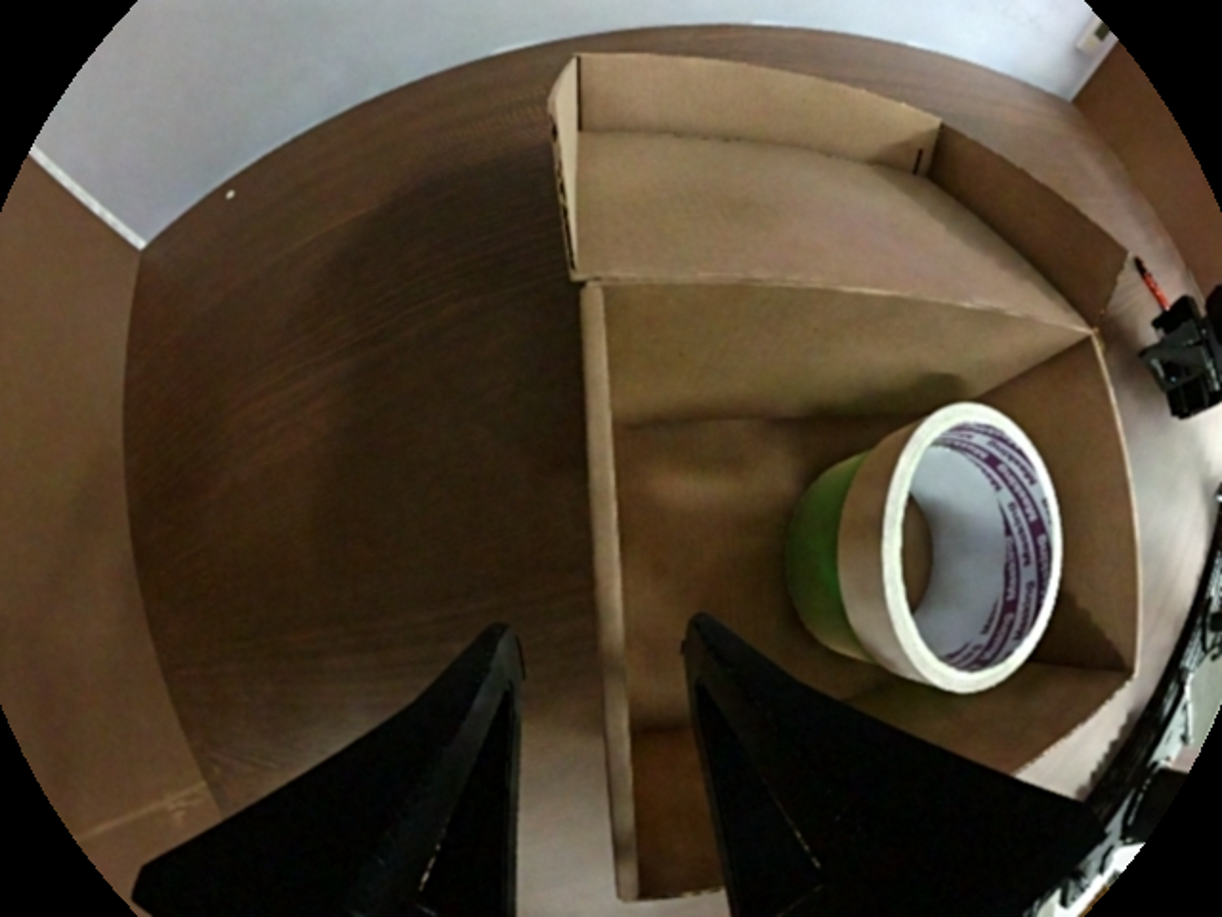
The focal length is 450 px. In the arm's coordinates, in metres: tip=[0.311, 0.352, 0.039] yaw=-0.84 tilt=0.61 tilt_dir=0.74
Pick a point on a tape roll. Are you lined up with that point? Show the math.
Tape roll: pixel (1016, 490)
Where the gripper would land, going straight down: (599, 603)
Offset right in the picture ≈ 0.153 m
Offset up in the picture ≈ 0.023 m
Picture right, in the arm's axes = (cos(yaw), sin(yaw)) = (cos(-0.84), sin(-0.84)) = (0.667, -0.745)
Picture up, in the arm's axes = (-sin(yaw), cos(yaw)) = (0.745, 0.667)
Move = offset right × picture right + offset up × picture up = 0.153 × (0.667, -0.745) + 0.023 × (0.745, 0.667) = (0.119, -0.099) m
New position = tip + move = (0.311, 0.352) + (0.119, -0.099) = (0.430, 0.253) m
Length of the move = √(0.119² + (-0.099)²) = 0.155 m
Lined up (within 0.02 m)? 0.155 ≥ 0.02, so no
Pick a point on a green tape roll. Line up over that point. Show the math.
Green tape roll: pixel (972, 511)
Where the gripper would land, going straight down: (599, 603)
Offset right in the picture ≈ 0.156 m
Offset up in the picture ≈ 0.018 m
Picture right, in the arm's axes = (cos(yaw), sin(yaw)) = (cos(-0.84), sin(-0.84)) = (0.667, -0.745)
Picture up, in the arm's axes = (-sin(yaw), cos(yaw)) = (0.745, 0.667)
Move = offset right × picture right + offset up × picture up = 0.156 × (0.667, -0.745) + 0.018 × (0.745, 0.667) = (0.117, -0.104) m
New position = tip + move = (0.311, 0.352) + (0.117, -0.104) = (0.428, 0.248) m
Length of the move = √(0.117² + (-0.104)²) = 0.157 m
Lined up before moving (within 0.02 m)? 0.157 ≥ 0.02, so no
